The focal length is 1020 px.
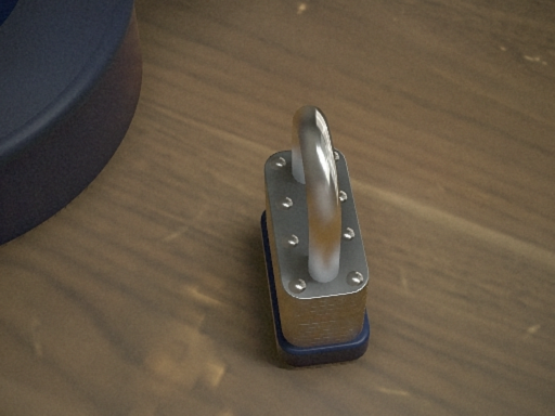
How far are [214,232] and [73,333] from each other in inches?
2.11

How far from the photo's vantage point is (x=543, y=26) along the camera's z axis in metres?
0.366

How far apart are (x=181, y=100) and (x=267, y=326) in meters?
0.091

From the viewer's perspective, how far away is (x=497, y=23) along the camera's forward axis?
36.7 cm

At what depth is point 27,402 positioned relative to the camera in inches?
11.52

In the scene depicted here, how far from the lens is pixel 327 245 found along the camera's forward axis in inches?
9.87

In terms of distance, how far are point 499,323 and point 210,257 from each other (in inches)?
3.53

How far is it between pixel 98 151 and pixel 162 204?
0.026 m

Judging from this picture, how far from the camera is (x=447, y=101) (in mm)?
349

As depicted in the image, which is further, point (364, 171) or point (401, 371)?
point (364, 171)

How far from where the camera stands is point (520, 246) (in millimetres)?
317

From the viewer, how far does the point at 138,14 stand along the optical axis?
0.373 m

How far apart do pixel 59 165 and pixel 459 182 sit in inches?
4.99

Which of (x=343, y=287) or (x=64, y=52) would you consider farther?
(x=64, y=52)

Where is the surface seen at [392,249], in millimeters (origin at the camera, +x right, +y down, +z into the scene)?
(36, 13, 318)

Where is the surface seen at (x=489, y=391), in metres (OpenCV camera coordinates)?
(0.061, 0.052, 0.292)

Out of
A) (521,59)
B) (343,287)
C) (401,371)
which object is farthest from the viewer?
(521,59)

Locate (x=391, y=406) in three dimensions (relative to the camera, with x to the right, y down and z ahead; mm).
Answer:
(32, 56, 290)

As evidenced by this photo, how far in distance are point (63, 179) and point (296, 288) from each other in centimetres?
9.3

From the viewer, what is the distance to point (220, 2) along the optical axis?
1.231 ft

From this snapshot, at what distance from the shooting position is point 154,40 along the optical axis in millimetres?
366

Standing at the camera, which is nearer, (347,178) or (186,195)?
(347,178)

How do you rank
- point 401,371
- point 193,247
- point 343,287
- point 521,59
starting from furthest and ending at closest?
point 521,59 > point 193,247 > point 401,371 > point 343,287
